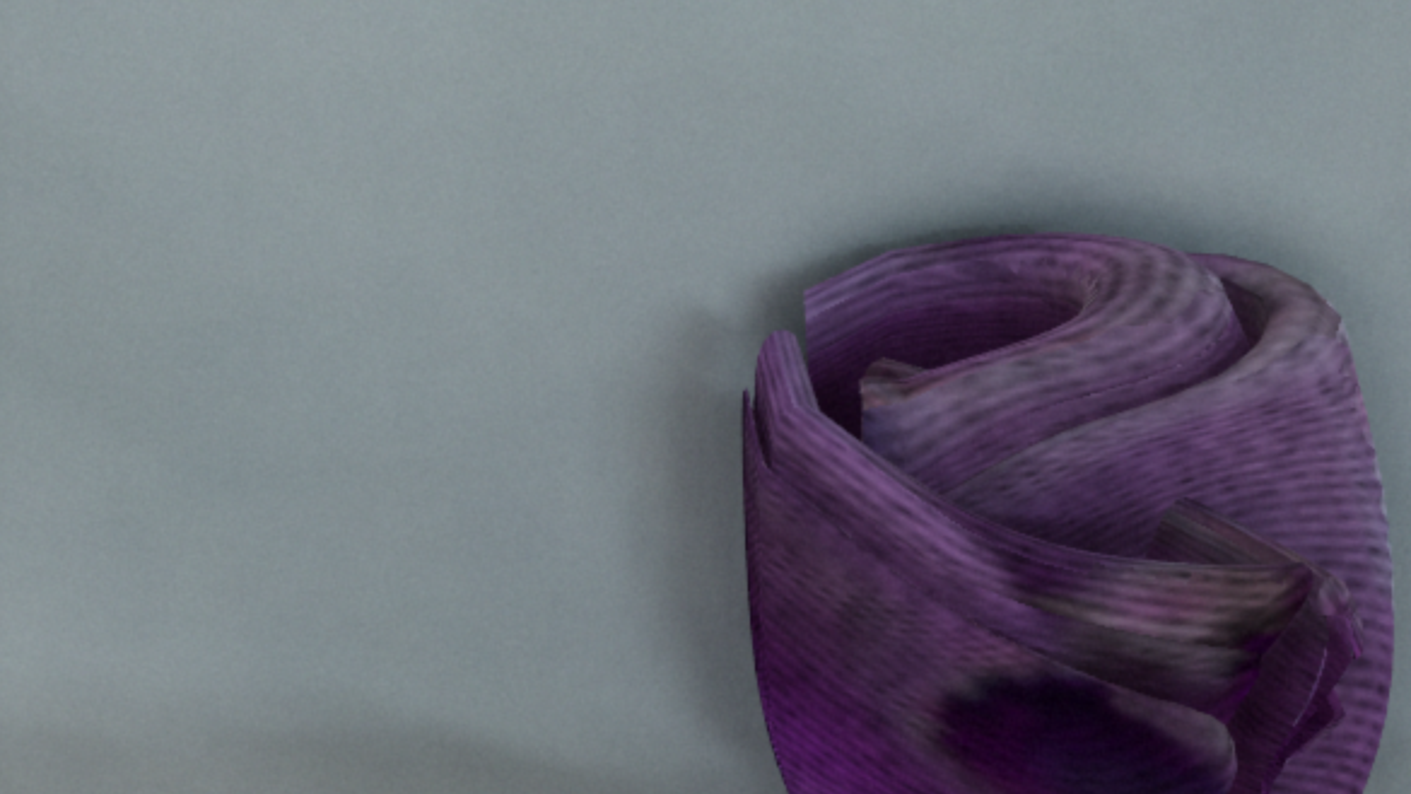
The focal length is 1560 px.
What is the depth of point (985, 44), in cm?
11.8
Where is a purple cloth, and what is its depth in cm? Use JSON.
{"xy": [1011, 703], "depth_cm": 10.2}
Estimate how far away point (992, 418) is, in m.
0.112
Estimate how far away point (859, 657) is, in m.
0.111
